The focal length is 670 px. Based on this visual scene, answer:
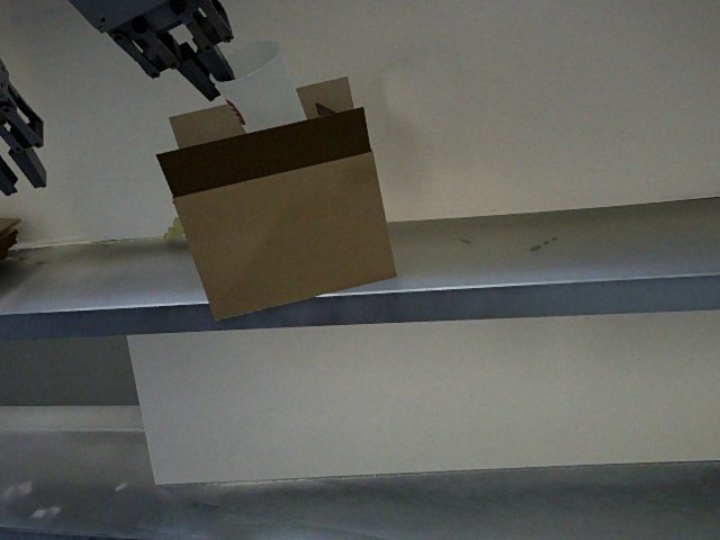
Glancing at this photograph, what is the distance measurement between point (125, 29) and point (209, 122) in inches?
6.61

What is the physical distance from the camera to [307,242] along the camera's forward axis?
65.5cm

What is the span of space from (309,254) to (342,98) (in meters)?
0.172

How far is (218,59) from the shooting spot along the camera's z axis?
1.933 feet

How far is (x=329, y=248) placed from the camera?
26.03 inches

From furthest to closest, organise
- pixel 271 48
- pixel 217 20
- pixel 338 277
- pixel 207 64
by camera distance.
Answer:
pixel 338 277 → pixel 271 48 → pixel 207 64 → pixel 217 20

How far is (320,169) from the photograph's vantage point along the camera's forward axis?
62.4 cm

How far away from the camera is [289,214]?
2.098 ft

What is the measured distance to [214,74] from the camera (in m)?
0.605

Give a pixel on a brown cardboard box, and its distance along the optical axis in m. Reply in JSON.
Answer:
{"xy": [248, 228], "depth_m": 0.640}

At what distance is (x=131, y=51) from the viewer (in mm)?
547

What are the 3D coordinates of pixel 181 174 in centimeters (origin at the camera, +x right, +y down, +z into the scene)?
(-16.1, -8.6, 60.4)

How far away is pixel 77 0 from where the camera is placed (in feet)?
1.602

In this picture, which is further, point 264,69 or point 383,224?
point 383,224

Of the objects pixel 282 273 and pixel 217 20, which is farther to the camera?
pixel 282 273

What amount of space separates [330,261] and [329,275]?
0.050 feet

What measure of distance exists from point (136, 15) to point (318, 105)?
0.221 meters

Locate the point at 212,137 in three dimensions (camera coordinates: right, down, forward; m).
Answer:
(-0.155, -0.138, 0.700)
